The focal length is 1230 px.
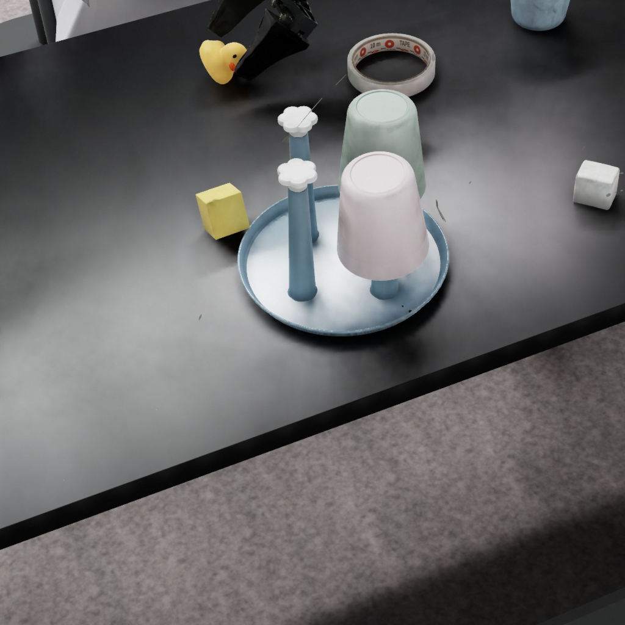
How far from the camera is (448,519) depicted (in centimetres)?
165.1

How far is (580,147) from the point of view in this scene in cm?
116.9

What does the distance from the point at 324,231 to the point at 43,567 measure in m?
0.762

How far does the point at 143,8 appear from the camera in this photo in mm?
1594

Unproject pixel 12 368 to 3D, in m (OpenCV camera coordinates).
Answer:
(-0.246, 0.046, 1.011)

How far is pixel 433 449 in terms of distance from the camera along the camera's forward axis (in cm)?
173.1

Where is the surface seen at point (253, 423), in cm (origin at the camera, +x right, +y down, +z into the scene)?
(-4.6, 8.6, 96.1)

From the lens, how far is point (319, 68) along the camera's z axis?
1274 millimetres

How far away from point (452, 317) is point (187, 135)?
34.9 centimetres

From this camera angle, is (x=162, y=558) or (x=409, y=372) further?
(x=162, y=558)

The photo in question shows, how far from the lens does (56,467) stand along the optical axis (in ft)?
3.086

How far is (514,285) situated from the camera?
3.443 feet

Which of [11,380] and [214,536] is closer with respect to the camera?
[11,380]

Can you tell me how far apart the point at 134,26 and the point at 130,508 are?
2.222 feet

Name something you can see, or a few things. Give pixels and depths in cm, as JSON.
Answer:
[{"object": "yellow toy duck", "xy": [215, 61], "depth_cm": 123.1}, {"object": "white tape roll", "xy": [400, 43], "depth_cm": 127.9}, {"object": "yellow block", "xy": [223, 220], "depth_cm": 108.3}, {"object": "pinkish white cup", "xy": [391, 226], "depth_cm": 94.7}, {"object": "white block", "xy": [592, 185], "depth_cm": 109.4}]

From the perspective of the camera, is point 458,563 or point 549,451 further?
point 549,451

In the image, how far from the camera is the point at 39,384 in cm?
99.8

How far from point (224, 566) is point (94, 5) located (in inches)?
29.19
